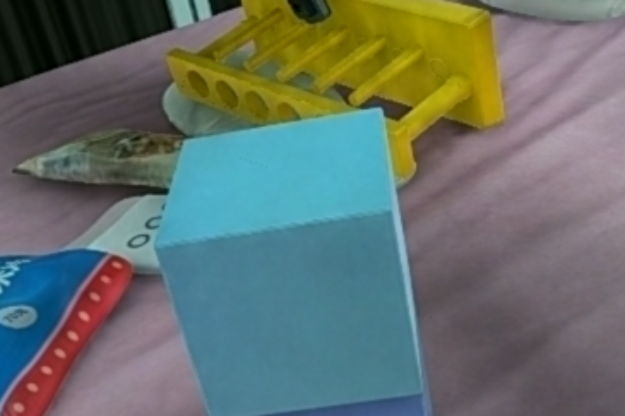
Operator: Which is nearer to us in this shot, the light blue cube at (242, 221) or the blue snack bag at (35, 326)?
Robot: light blue cube
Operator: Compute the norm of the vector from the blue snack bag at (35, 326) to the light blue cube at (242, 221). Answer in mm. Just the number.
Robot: 227
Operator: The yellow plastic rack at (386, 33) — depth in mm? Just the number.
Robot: 623
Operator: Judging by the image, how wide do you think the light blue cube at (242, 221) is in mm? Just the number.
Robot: 72
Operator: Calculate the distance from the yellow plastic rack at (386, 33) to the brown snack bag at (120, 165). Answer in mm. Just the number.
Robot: 184
